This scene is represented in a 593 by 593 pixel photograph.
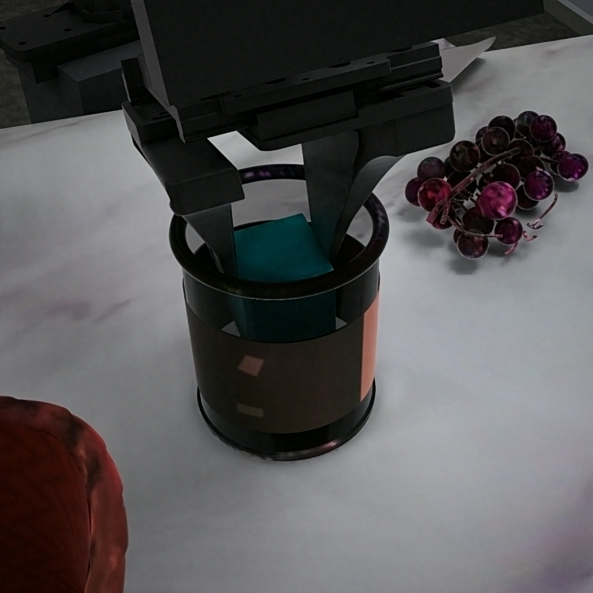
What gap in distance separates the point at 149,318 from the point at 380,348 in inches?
4.88

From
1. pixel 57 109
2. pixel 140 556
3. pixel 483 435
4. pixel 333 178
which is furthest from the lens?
pixel 57 109

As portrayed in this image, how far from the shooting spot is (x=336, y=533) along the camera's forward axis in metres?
0.349

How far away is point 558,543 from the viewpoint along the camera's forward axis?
0.343m

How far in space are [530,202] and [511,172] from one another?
0.033 meters

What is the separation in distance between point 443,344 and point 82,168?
281 millimetres

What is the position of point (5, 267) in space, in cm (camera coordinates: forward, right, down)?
(49.2, -16.8, -1.7)

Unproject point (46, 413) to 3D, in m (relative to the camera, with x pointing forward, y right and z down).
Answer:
(0.171, -0.050, 0.023)

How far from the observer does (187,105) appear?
23.7 centimetres

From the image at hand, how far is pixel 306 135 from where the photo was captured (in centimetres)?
24.2

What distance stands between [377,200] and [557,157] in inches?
9.00

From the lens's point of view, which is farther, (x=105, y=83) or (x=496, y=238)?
(x=105, y=83)

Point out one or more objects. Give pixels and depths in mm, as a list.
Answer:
- black cup [247,346]: 336 mm
- dark red grapes [475,235]: 461 mm

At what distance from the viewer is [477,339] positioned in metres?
0.435

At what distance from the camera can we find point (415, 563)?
33.8cm

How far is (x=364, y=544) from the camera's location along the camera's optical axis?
13.58 inches

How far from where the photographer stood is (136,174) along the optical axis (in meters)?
0.565

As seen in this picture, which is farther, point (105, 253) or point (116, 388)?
point (105, 253)
